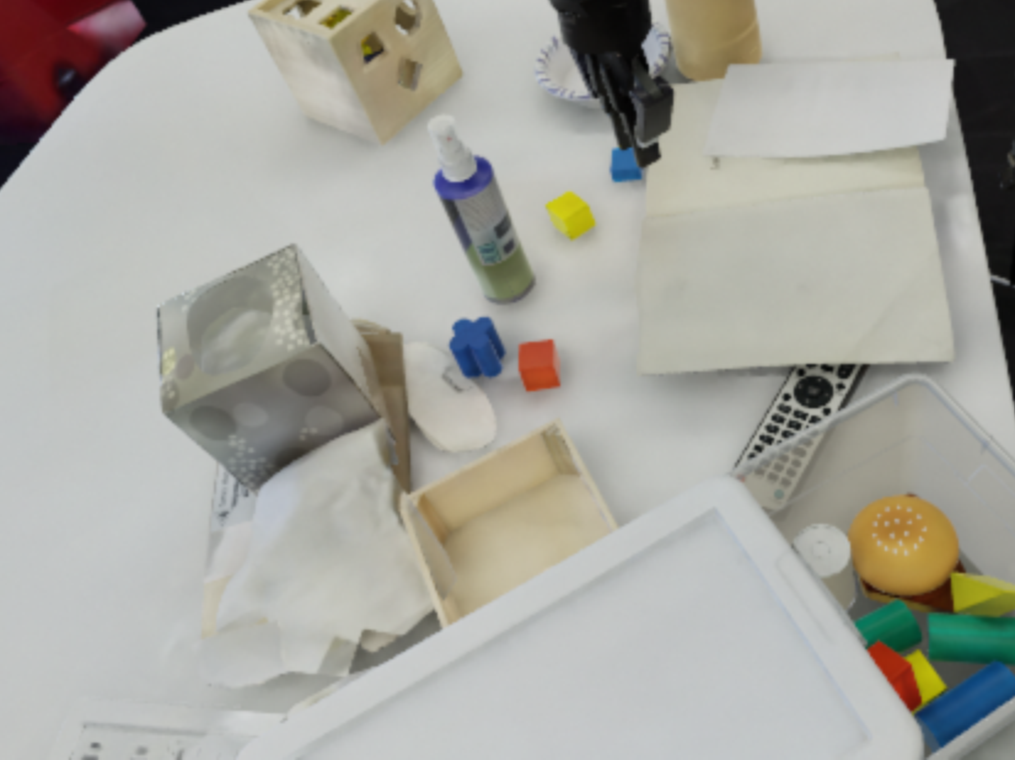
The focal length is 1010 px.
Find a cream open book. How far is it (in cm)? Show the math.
Pixel: (858, 225)
Opposite edges: (641, 229), (933, 217)
Apparent size = √((933 − 641)² + (229 − 217)²) = 292 px
True size ≈ 24.7 cm
Depth = focal length × true size / apparent size = 1010 × 24.7 / 292 = 85.4 cm
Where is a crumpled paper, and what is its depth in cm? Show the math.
Pixel: (369, 569)
Opposite edges: (216, 624), (420, 513)
Apparent size = √((420 − 216)² + (624 − 513)²) = 232 px
True size ≈ 15.9 cm
Depth = focal length × true size / apparent size = 1010 × 15.9 / 232 = 69.2 cm
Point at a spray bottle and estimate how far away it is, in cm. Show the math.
Pixel: (470, 217)
Opposite edges: (457, 238), (511, 214)
Apparent size = √((511 − 457)² + (238 − 214)²) = 59 px
True size ≈ 5.0 cm
Depth = focal length × true size / apparent size = 1010 × 5.0 / 59 = 85.6 cm
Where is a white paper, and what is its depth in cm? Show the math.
Pixel: (854, 124)
Opposite edges: (715, 112), (948, 106)
Apparent size = √((948 − 715)² + (112 − 106)²) = 233 px
True size ≈ 21.4 cm
Depth = focal length × true size / apparent size = 1010 × 21.4 / 233 = 92.8 cm
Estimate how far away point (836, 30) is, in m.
1.092
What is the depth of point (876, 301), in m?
0.790
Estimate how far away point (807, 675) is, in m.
0.534
